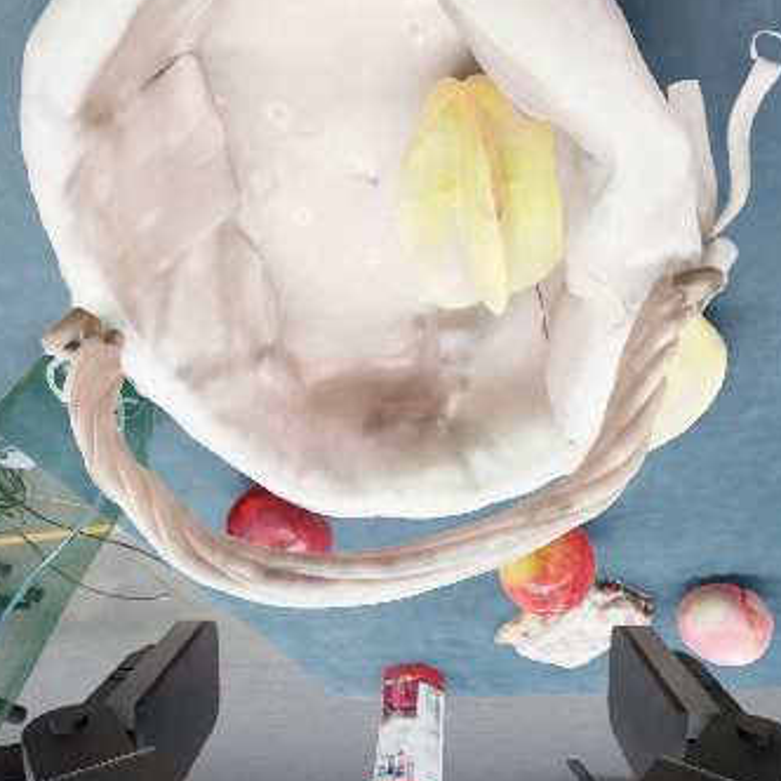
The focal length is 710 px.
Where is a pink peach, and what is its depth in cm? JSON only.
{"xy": [730, 624], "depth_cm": 57.6}
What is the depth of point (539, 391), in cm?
29.1
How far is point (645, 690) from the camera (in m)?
0.119
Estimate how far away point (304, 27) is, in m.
0.256
